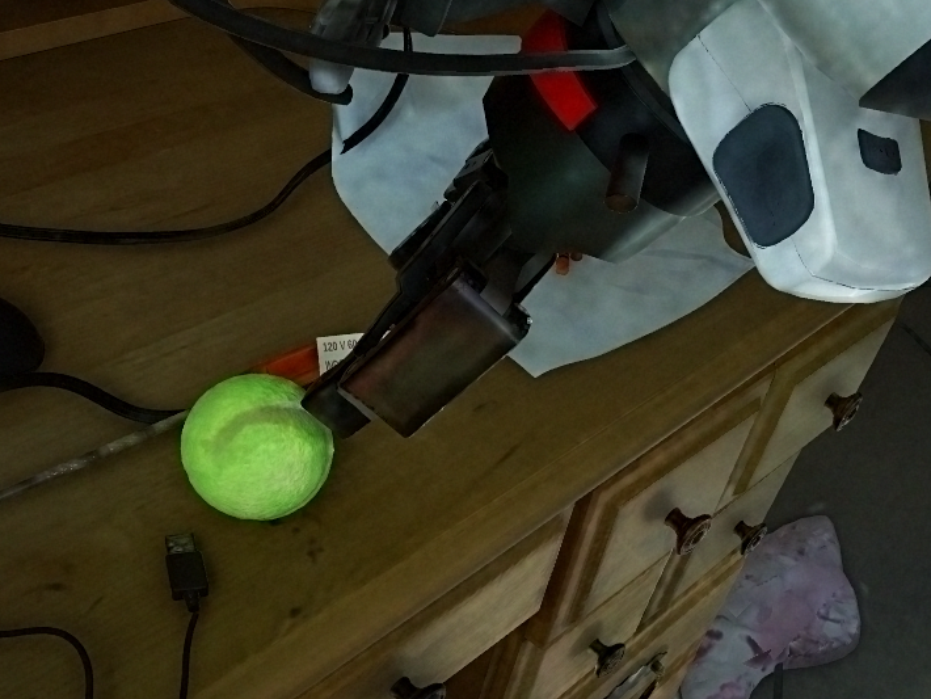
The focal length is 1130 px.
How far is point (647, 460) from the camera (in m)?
0.624
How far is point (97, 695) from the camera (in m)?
0.421
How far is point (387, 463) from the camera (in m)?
0.532
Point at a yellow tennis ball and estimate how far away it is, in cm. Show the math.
Pixel: (234, 422)
Endpoints: (216, 385), (294, 510)
Size in pixels = sqrt((294 - 216)^2 + (510 - 385)^2) = 147 px
Real size: about 6.1 cm
Depth = focal length * real size / size in pixels = 1130 * 6.1 / 147 = 46.9 cm
